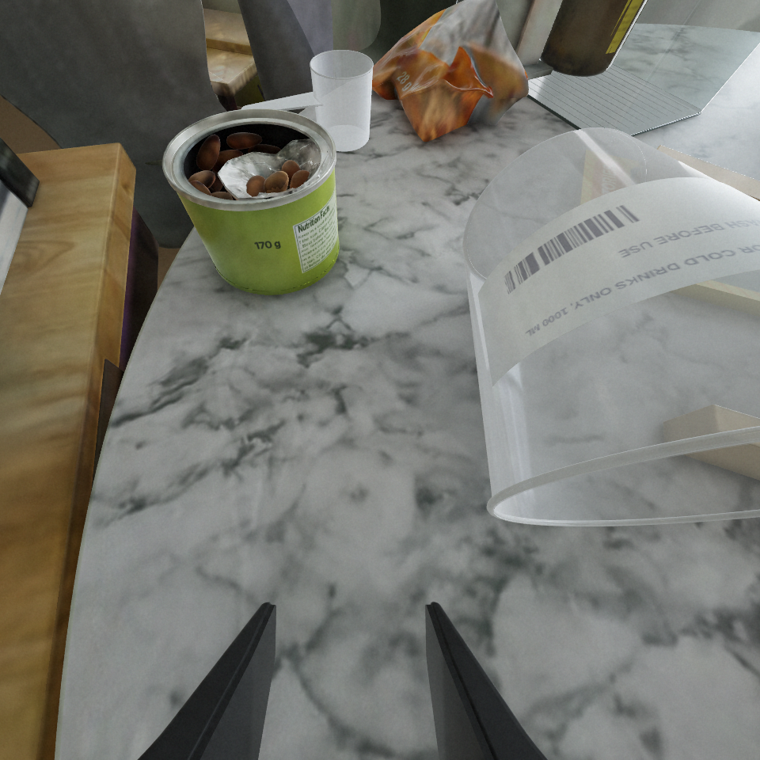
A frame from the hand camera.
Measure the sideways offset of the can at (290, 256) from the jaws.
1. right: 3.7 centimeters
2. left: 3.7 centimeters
2.
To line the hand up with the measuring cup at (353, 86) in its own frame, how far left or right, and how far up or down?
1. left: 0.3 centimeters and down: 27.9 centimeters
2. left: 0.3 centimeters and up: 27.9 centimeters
2.
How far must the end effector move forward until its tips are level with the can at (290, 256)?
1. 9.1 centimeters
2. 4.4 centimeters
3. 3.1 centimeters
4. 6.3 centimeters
1.
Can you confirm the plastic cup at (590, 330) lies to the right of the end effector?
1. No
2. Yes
2.
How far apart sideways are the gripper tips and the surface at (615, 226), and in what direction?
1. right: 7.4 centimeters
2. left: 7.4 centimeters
1.
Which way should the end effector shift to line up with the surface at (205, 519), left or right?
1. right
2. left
2.
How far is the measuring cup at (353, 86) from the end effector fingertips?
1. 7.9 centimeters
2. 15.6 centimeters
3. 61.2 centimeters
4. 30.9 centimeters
4.
